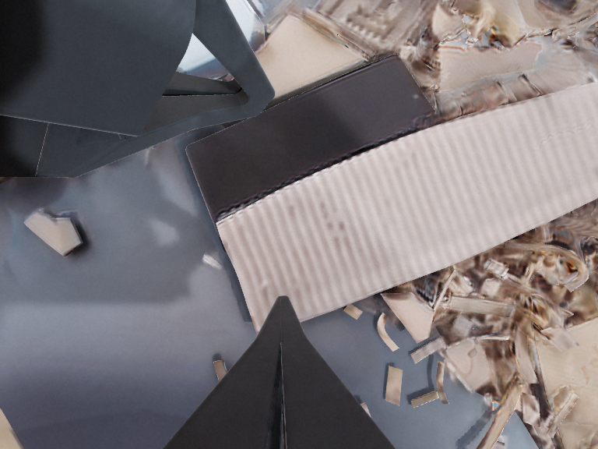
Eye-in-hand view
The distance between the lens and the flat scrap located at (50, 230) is 0.15 m.
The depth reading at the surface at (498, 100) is 0.16 m.
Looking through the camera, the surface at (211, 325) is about 0.15 m away.
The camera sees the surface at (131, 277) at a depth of 0.15 m.
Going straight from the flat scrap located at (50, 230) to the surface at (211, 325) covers 0.12 m.
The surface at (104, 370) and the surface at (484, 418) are 0.22 m apart.
